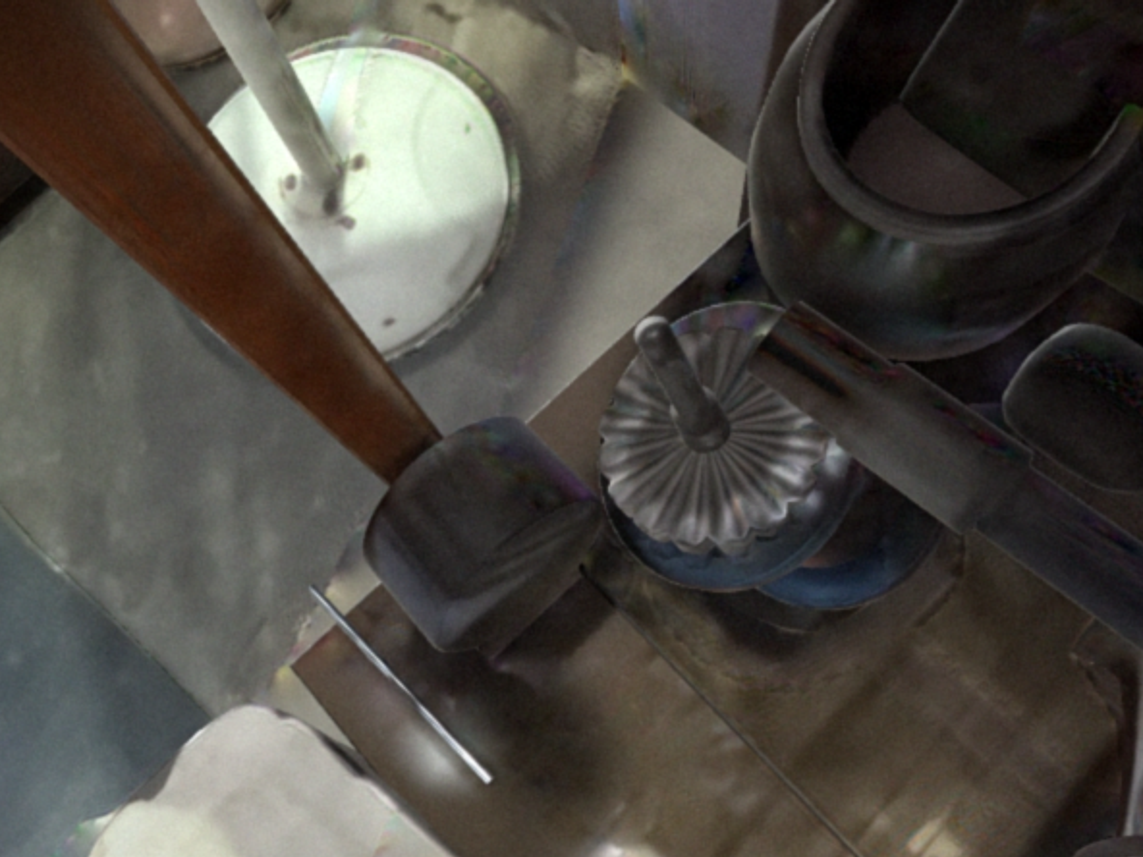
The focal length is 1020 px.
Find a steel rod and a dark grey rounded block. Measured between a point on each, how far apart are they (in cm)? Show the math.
Steel rod: at (437, 724), depth ~ 69.0 cm
Dark grey rounded block: at (475, 524), depth ~ 56.2 cm
Offset across the image ~ 14.6 cm
Depth offset = 69.0 - 56.2 = 12.8 cm
Total distance = sqrt(offset across the image**2 + depth offset**2) = sqrt(14.6**2 + 12.8**2) = 19.4 cm
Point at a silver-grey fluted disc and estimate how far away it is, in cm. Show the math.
Location: (719, 431)
Edge pixels: (672, 541), (753, 338)
Size in pixels = sqrt((753 - 672)**2 + (541 - 338)**2) = 219 px
Real size ~ 11.7 cm
Depth = focal length * real size / size in pixels = 1020 * 11.7 / 219 = 54.5 cm
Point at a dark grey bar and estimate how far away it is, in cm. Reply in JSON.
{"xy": [966, 458], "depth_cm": 35.5}
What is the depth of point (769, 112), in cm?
63.1
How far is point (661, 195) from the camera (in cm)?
105.4
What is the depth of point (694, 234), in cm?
103.5
